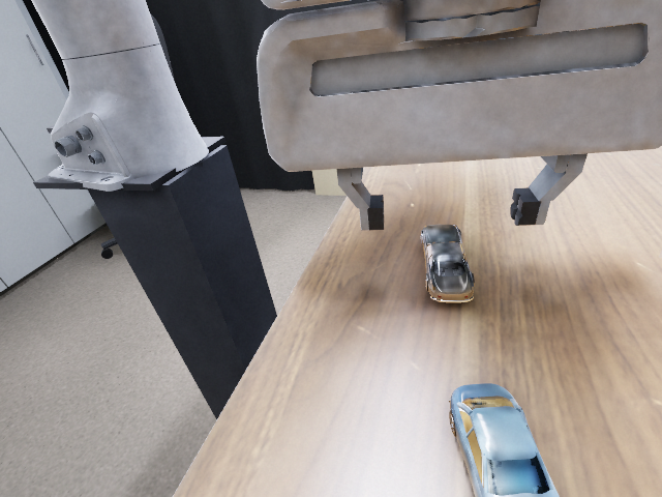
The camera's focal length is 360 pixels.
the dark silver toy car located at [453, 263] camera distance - 0.219 metres
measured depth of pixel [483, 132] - 0.173 metres
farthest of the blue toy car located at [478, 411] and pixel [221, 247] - pixel [221, 247]
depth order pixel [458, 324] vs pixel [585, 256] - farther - pixel [585, 256]
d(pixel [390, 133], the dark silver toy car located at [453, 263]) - 0.091 metres
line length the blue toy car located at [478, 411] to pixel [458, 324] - 0.067 metres
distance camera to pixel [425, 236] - 0.253 metres
